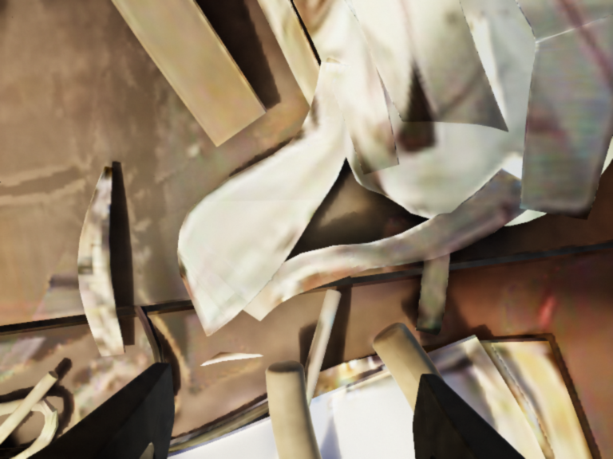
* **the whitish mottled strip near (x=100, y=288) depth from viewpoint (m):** 0.187
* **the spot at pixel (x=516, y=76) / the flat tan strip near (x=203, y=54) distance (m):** 0.090
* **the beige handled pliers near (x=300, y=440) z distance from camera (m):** 0.169
